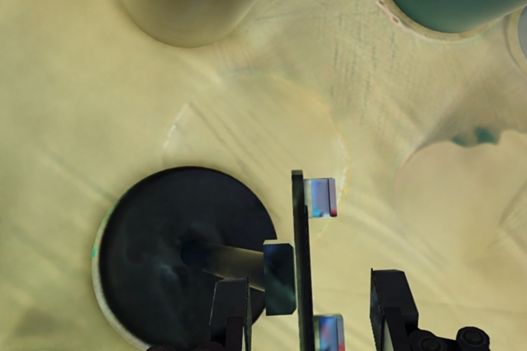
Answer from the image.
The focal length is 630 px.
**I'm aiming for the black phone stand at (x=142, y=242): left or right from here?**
left

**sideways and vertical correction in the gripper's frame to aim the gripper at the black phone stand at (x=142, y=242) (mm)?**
left by 78 and down by 82

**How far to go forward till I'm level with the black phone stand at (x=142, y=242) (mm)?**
137

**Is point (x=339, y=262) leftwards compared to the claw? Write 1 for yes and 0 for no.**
0

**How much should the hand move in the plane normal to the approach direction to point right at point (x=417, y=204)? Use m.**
right by 0.078 and down by 0.096

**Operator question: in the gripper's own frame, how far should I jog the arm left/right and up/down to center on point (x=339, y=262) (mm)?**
right by 28 and down by 116

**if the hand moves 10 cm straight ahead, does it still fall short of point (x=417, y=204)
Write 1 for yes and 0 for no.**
1

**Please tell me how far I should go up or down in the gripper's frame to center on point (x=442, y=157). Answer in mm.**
down by 75

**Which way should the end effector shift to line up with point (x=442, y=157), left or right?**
right

